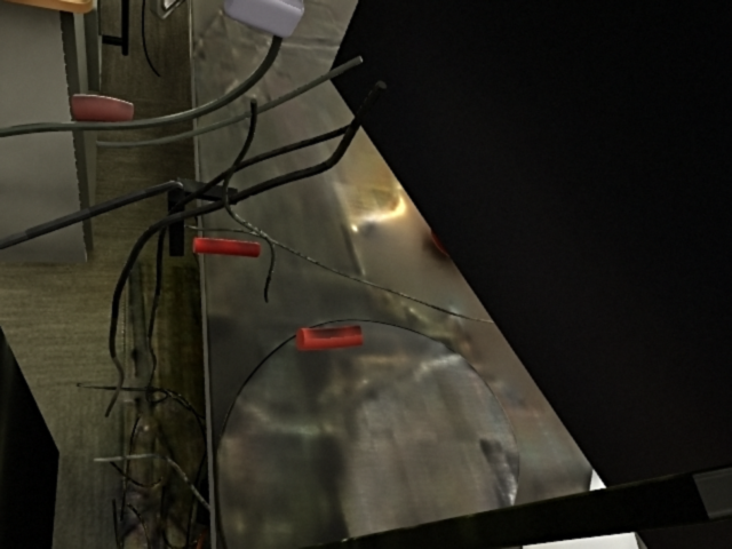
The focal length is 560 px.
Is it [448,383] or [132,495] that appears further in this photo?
[132,495]

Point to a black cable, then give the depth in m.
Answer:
(301,173), 0.368 m

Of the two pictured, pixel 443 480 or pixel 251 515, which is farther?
pixel 443 480

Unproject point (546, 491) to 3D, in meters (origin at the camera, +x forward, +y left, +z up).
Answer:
(0.469, -0.150, -0.181)

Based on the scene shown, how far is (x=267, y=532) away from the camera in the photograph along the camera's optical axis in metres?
0.37

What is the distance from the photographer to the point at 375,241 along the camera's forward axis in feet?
1.72

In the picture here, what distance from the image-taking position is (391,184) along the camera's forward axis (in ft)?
1.85

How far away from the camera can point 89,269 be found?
95.1cm

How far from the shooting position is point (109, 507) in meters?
0.81

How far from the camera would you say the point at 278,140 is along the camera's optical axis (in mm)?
536

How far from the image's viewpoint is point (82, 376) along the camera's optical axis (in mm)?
872

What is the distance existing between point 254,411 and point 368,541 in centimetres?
18.6

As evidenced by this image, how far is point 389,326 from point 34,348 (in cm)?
66.1

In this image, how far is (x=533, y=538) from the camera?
0.572ft

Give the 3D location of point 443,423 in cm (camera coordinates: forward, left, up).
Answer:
(45.3, -6.2, -12.0)

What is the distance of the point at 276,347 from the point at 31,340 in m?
0.62

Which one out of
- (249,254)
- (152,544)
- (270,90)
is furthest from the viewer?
(152,544)

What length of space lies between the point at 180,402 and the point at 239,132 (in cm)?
52.8
